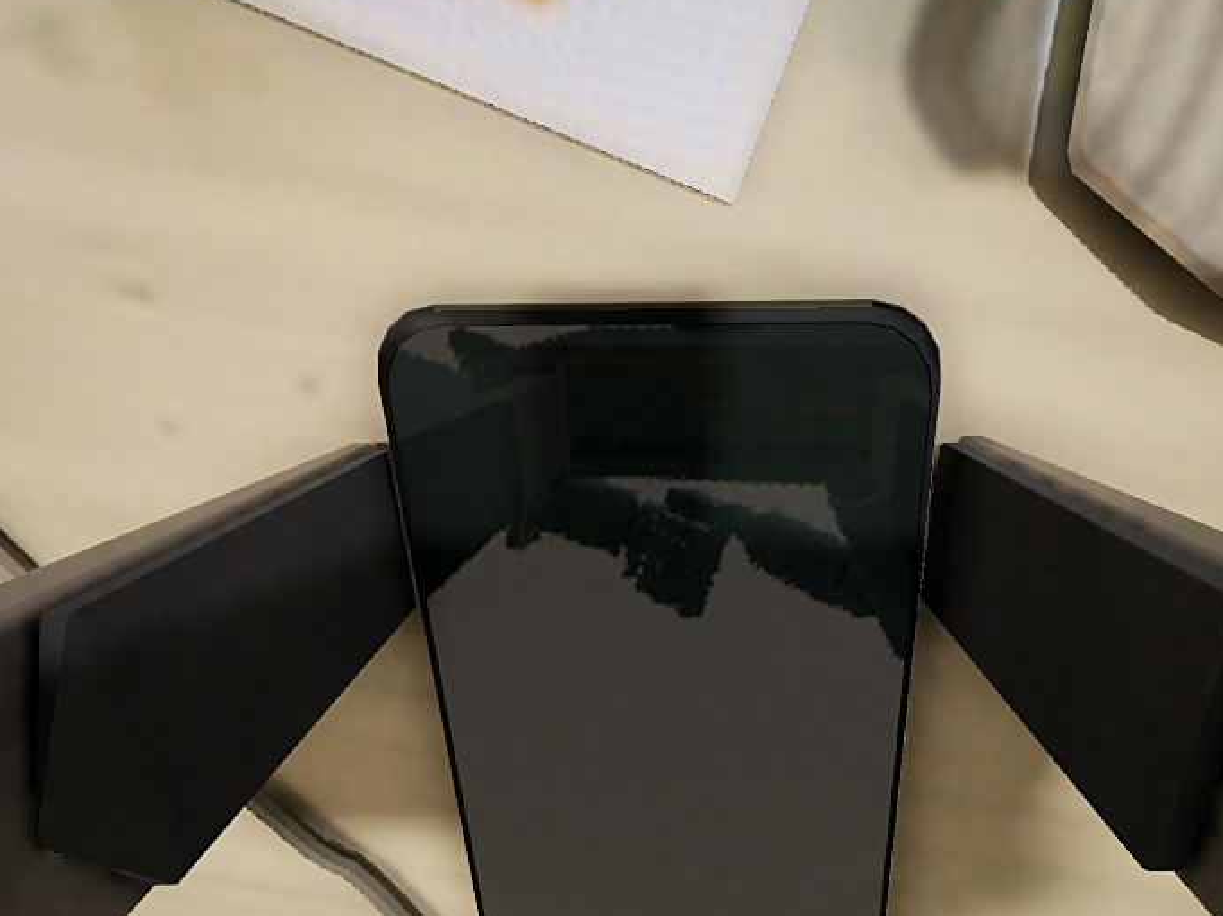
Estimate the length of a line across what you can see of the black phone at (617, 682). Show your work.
Real size ~ 8.4 cm
Opposite edges: (433, 682), (910, 682)
Apparent size = 910 - 433 = 477 px
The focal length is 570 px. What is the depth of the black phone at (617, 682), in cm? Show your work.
Depth = focal length * real size / apparent size = 570 * 8.4 / 477 = 10.0 cm
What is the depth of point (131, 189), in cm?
8.7
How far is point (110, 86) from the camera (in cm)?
8.2
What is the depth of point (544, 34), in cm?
7.6
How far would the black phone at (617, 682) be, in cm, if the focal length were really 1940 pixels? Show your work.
Depth = focal length * real size / apparent size = 1940 * 8.4 / 477 = 34.2 cm
